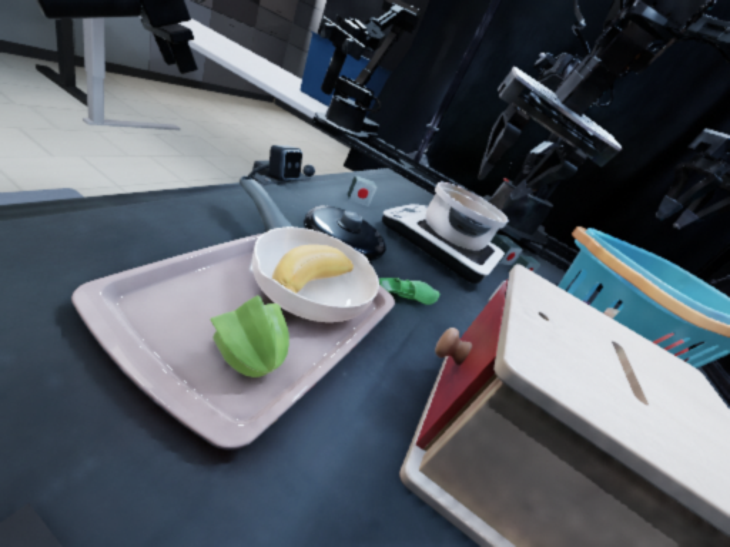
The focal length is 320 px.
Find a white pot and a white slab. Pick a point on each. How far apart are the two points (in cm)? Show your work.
White pot: pixel (482, 222), depth: about 44.0 cm
White slab: pixel (476, 268), depth: about 43.5 cm
Offset across the image: about 6.3 cm
Depth offset = 44.0 - 43.5 = 0.5 cm
Total distance = sqrt(offset across the image^2 + depth offset^2) = sqrt(6.3^2 + 0.5^2) = 6.3 cm
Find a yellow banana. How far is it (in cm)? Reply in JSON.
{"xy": [292, 265], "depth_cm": 27.0}
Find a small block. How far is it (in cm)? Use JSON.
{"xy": [361, 185], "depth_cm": 53.0}
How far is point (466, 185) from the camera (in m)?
0.963
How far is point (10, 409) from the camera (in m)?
0.150
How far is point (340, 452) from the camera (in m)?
0.196
